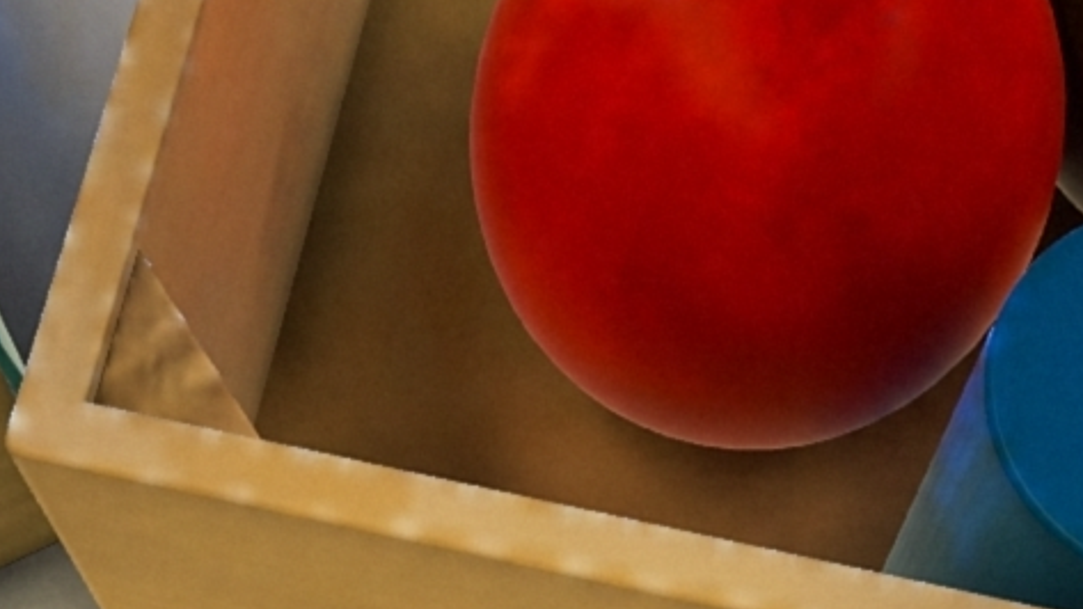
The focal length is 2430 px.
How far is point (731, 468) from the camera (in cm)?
22.9
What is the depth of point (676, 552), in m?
0.165
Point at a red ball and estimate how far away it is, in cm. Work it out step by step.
Location: (740, 74)
Opposite edges: (469, 124), (1064, 124)
Span in the image = 1064 - 469 = 595 px
Real span: about 4.7 cm
Depth = focal length * real span / span in the image = 2430 * 4.7 / 595 = 19.2 cm
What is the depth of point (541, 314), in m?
0.203
